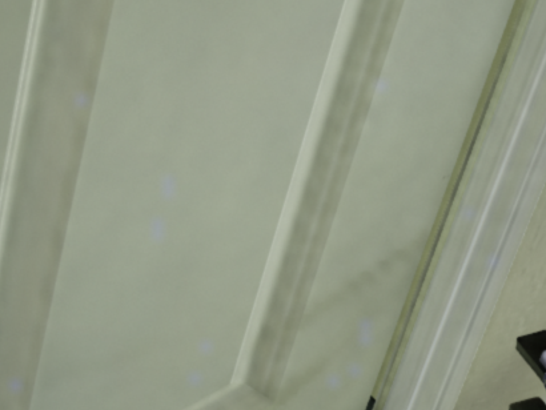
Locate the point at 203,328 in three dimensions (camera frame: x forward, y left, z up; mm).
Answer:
(1315, 38, -67)

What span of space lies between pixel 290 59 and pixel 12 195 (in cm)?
16.2

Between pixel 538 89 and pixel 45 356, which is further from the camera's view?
pixel 538 89

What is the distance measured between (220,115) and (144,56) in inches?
3.58

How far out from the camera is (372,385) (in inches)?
60.40

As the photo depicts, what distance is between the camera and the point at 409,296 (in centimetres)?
148.4

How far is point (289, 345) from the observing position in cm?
141.0

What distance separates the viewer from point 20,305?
1.178 metres

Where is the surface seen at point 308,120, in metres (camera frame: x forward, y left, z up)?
(1.239, -0.018, 0.043)

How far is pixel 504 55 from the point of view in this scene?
134.3 centimetres

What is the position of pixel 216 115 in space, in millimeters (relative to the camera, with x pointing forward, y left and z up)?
(1172, 27, 44)

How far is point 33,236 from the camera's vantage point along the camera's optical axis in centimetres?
114.3

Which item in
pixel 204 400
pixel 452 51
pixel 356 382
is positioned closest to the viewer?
pixel 452 51

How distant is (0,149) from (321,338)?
1.350 feet

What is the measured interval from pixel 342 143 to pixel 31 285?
211 millimetres

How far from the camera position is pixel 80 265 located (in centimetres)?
117.8

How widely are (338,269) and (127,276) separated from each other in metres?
0.200

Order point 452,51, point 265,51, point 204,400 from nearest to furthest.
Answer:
point 265,51 → point 452,51 → point 204,400

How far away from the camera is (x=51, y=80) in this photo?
3.510ft

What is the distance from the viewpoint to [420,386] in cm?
156.1

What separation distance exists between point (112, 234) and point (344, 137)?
168mm

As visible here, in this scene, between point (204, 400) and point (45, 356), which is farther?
point (204, 400)
